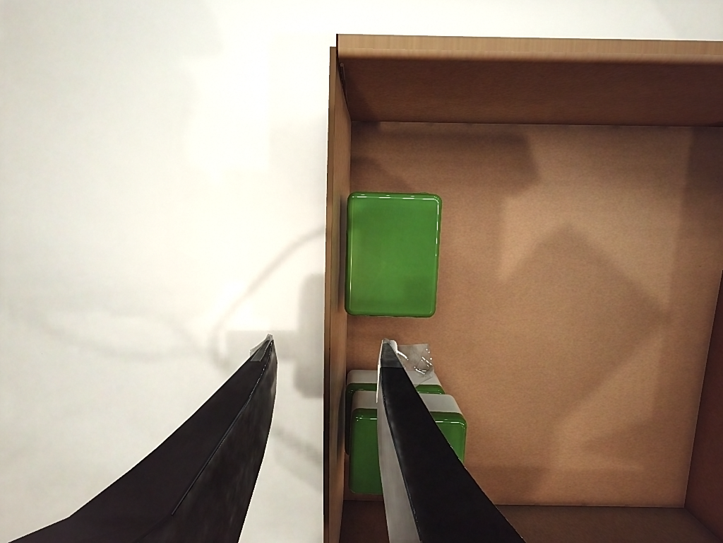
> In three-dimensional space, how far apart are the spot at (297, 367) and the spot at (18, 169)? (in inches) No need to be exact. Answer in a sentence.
The 3D distance between the spot at (297, 367) and the spot at (18, 169) comes to 6 inches.
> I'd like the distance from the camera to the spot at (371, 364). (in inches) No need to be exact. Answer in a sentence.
The spot at (371, 364) appears at a camera distance of 7 inches.
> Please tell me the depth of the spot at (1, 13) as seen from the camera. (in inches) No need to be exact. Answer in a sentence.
Relative to the camera, the spot at (1, 13) sits at a depth of 6 inches.
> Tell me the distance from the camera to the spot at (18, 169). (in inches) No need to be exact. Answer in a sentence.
The distance from the camera to the spot at (18, 169) is 6 inches.
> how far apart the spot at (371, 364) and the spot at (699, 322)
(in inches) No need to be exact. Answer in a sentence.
The 3D distance between the spot at (371, 364) and the spot at (699, 322) comes to 6 inches.
